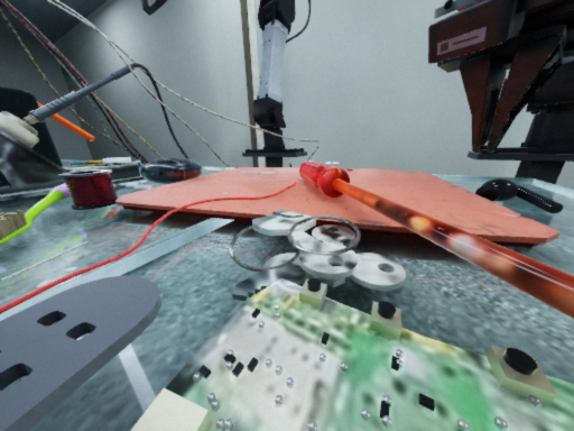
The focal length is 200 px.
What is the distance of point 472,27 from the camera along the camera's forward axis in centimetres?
12.3

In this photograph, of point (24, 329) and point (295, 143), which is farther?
point (295, 143)

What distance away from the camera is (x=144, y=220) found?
0.489ft

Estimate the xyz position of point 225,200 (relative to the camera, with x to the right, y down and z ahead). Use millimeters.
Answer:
(-44, -11, 144)

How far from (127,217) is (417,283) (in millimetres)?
195

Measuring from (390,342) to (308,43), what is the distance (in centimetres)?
146.2

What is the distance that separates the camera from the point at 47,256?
10.3 cm

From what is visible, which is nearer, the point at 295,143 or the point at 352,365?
the point at 352,365

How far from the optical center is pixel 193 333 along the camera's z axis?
0.193 ft

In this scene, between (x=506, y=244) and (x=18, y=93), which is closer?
(x=506, y=244)

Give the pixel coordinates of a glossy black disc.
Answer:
(173, 166)

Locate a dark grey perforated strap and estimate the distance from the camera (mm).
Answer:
[63,359], 29 mm

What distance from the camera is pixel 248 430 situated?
3.1cm

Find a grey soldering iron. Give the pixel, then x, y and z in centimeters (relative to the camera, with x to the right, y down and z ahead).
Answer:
(43, 115), at (-27.3, -11.2, 22.3)

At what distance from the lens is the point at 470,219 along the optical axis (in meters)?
0.099

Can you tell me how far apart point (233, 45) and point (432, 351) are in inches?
70.35

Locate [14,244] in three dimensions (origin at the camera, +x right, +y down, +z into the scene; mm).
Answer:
(-161, 17, 117)

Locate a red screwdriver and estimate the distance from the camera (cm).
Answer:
(547, 281), 3.6 cm

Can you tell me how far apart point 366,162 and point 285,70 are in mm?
750

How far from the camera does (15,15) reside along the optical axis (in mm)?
364

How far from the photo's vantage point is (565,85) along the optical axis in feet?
1.053
